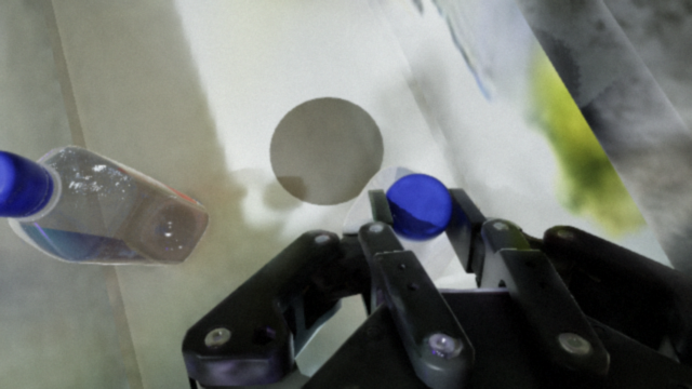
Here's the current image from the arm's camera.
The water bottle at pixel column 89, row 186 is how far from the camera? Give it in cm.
It's roughly 20.3 cm from the lens.

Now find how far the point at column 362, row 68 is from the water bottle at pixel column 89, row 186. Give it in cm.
26.2 cm

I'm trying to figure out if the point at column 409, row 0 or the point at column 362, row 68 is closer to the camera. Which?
The point at column 409, row 0 sits closer.

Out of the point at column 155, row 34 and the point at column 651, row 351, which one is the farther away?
That's the point at column 155, row 34.

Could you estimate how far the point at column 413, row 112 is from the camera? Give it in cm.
Roughly 35.7 cm from the viewpoint.

